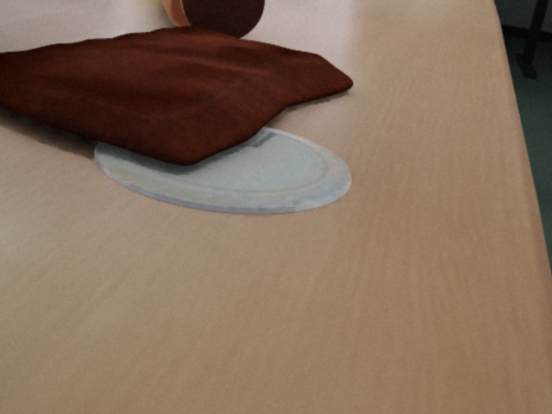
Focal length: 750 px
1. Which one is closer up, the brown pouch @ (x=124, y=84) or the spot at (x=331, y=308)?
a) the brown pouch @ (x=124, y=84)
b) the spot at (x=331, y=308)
b) the spot at (x=331, y=308)
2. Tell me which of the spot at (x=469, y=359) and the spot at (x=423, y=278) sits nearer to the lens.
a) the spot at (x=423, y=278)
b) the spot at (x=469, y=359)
b) the spot at (x=469, y=359)
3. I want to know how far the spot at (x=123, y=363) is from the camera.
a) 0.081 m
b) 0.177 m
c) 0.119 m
c) 0.119 m
